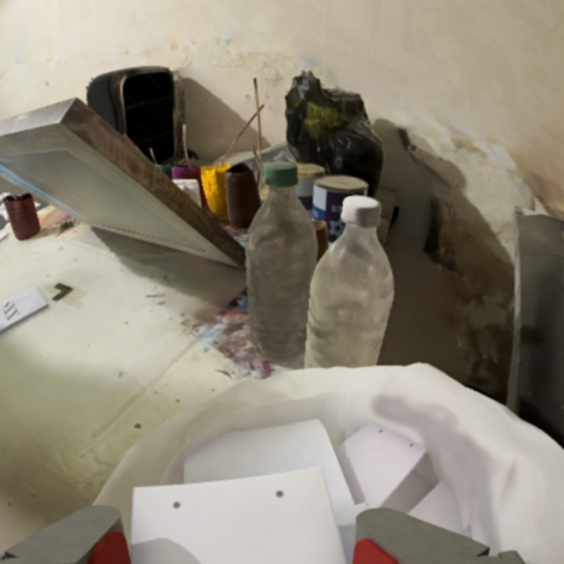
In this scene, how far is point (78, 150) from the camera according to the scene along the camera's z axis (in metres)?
0.29

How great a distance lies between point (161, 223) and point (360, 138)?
1.461ft

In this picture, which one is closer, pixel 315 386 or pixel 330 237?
pixel 315 386

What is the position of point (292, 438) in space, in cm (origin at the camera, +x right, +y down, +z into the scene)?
(0.8, 11.0, 23.8)

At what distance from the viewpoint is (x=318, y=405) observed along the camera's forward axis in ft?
0.89

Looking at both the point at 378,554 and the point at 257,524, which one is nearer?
the point at 378,554

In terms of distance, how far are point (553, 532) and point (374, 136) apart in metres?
0.73

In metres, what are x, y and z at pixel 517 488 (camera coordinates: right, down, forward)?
(0.124, 0.102, 0.137)

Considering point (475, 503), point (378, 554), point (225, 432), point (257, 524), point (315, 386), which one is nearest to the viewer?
point (378, 554)

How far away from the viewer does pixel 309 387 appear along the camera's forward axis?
27.6cm

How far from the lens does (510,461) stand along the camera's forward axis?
0.496ft

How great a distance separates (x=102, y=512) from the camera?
0.354 feet

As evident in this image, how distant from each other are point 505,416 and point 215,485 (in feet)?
0.56

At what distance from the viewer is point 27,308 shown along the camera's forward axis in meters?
0.48

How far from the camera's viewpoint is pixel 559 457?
5.62 inches

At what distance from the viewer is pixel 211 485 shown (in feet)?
0.46

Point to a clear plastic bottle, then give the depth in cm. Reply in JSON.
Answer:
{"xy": [342, 315], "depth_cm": 28.9}

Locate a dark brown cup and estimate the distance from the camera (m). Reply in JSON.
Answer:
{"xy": [238, 207], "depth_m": 0.682}

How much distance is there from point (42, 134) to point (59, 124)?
0.166 feet
